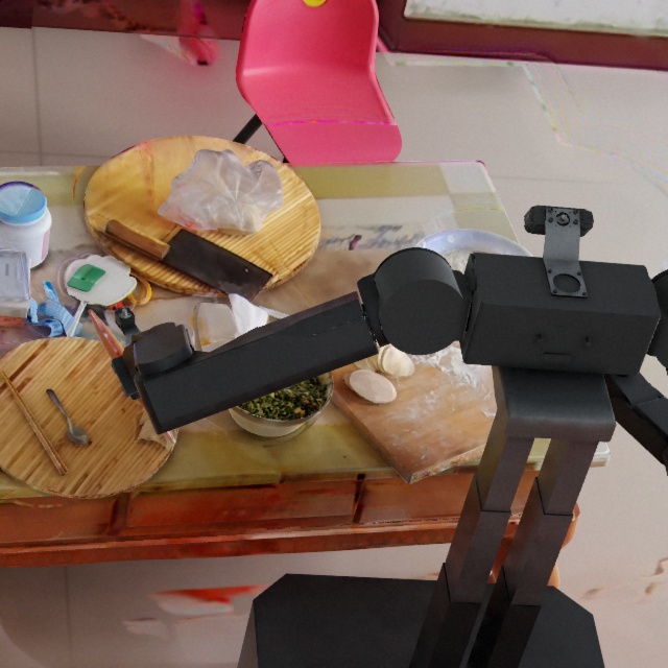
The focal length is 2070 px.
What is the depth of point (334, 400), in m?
3.57
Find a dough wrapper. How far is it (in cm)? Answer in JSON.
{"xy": [397, 368], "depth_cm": 361.1}
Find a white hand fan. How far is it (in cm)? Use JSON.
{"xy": [112, 288], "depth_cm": 367.1}
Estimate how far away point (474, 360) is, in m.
2.92
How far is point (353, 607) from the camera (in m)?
3.56
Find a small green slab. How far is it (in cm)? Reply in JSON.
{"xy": [91, 272], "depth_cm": 368.6}
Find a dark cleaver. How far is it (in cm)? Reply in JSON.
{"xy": [206, 266], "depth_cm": 373.4}
